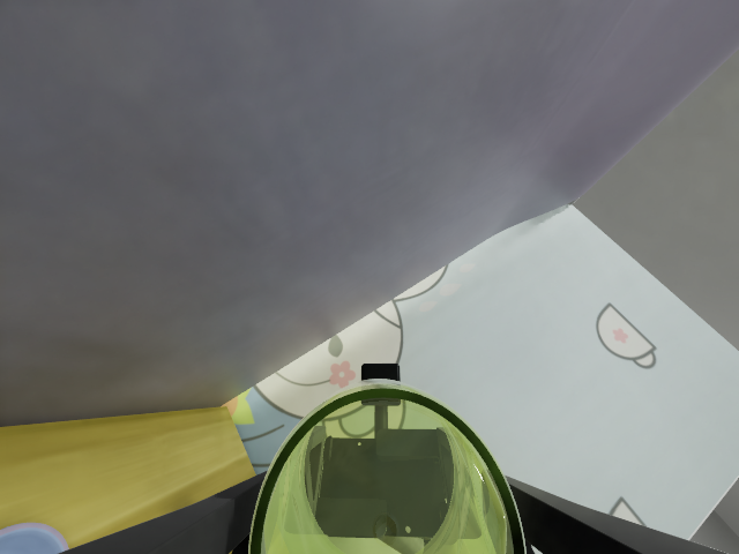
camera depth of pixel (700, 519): 47.2cm.
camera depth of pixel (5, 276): 12.4cm.
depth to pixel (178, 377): 30.6cm.
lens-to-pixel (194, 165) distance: 13.1cm.
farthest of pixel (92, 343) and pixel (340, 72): Pixel (92, 343).
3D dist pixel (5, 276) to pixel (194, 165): 10.0cm.
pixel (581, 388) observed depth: 55.0cm.
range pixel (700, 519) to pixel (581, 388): 26.2cm.
